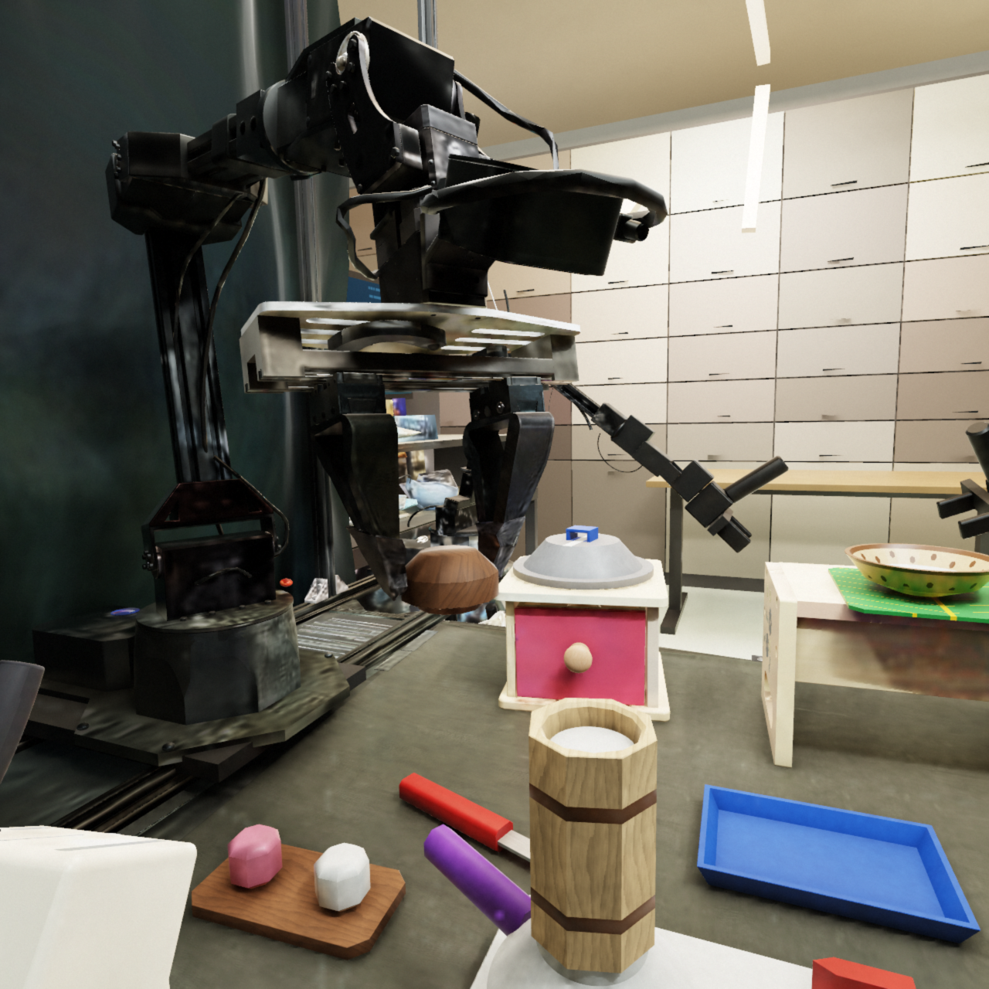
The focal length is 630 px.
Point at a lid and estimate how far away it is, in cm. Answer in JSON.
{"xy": [593, 555], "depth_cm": 58.0}
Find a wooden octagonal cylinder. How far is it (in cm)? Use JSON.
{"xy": [587, 837], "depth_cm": 20.0}
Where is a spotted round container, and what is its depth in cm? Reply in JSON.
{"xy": [913, 566], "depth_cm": 49.1}
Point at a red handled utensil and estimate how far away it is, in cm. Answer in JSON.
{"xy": [453, 813], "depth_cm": 40.2}
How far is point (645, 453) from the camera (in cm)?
86.5
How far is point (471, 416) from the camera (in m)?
0.316
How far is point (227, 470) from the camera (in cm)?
54.0
